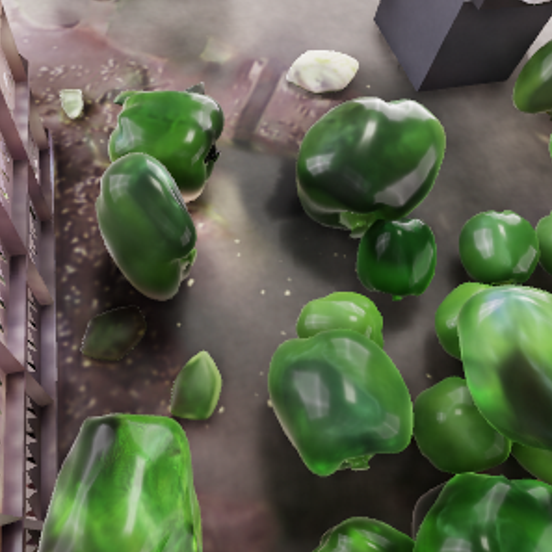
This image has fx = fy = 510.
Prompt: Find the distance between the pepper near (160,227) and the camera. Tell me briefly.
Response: It's roughly 36.2 cm from the lens.

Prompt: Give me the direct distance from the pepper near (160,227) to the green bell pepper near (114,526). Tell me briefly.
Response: I get 18.6 cm.

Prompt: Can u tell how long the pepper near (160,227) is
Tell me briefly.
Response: I'd put the pepper near (160,227) at 11.2 cm.

